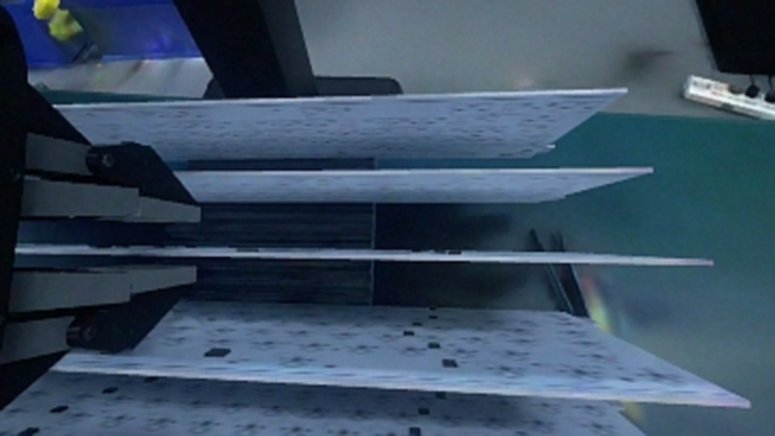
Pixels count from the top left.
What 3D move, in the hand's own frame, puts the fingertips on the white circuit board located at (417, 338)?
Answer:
My fingers reach the white circuit board located at (417, 338) once I move 9.8 centimetres right, 4.0 centimetres down and 3.1 centimetres forward.
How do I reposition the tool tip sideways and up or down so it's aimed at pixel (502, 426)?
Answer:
Aligning the claw with pixel (502, 426) in the gripper's frame takes 13.2 centimetres right and 7.4 centimetres down.
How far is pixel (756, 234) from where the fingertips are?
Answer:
Measured from the fingertips, pixel (756, 234) is 35.3 centimetres away.
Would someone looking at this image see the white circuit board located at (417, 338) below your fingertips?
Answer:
Yes.
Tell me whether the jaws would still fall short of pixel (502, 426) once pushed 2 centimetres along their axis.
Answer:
yes
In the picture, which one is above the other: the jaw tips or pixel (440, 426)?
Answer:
In the picture, the jaw tips are above pixel (440, 426).
